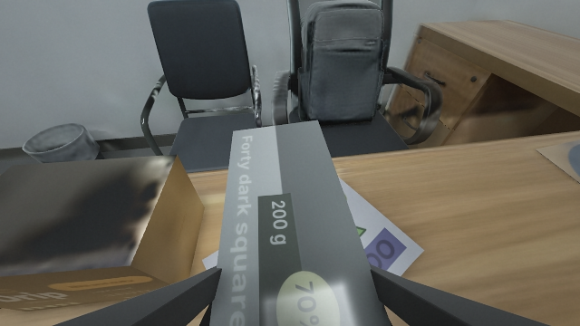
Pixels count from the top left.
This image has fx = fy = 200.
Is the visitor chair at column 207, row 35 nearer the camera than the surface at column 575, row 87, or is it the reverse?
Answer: That's the surface at column 575, row 87.
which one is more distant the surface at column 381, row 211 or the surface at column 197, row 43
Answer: I'd go with the surface at column 197, row 43.
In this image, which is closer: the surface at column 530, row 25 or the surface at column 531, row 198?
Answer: The surface at column 531, row 198, it seems.
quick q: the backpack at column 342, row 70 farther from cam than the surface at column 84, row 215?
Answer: yep
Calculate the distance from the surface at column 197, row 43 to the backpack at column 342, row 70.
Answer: 0.655 m or so.
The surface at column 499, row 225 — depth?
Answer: Estimated at 0.248 m.
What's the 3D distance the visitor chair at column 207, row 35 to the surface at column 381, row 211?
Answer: ~1.022 m
